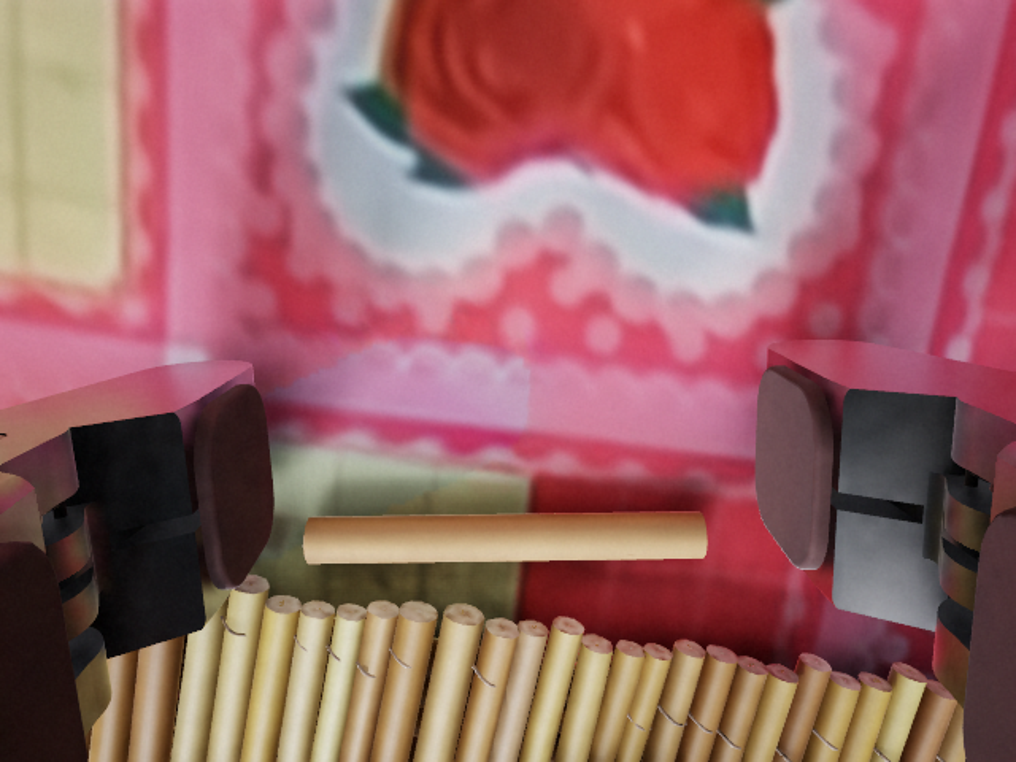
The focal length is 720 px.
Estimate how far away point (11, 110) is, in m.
0.138
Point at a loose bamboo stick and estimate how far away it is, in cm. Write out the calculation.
Location: (507, 538)
Endpoints: (303, 540), (706, 534)
Size in the image = √((706 - 303)² + (540 - 534)²) = 403 px
Physical size ≈ 8.2 cm
Depth = focal length · physical size / size in the image = 720 · 8.2 / 403 = 14.7 cm
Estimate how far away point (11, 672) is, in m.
0.057
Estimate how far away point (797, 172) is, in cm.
14.1
